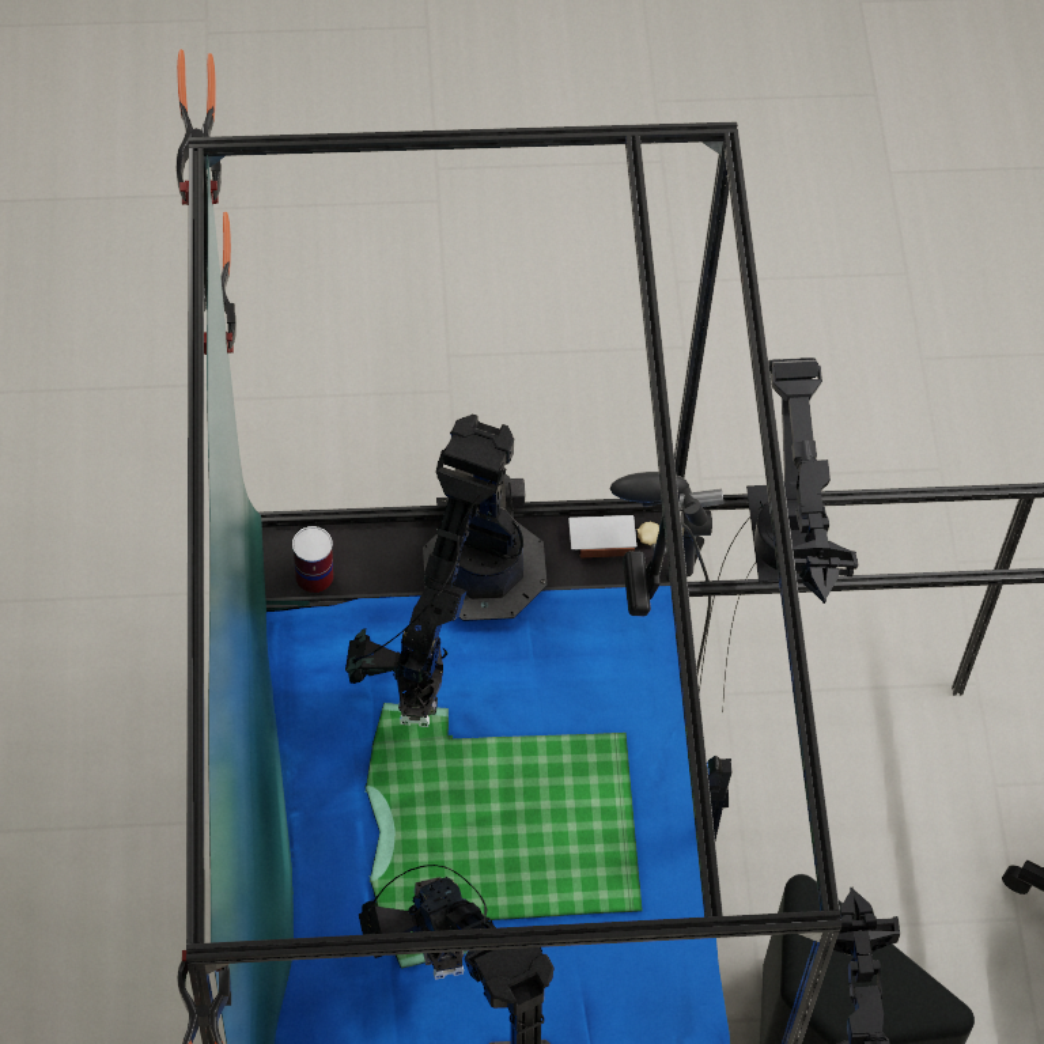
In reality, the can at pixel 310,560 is 0.07 metres wide.
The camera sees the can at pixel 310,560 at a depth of 4.52 metres.
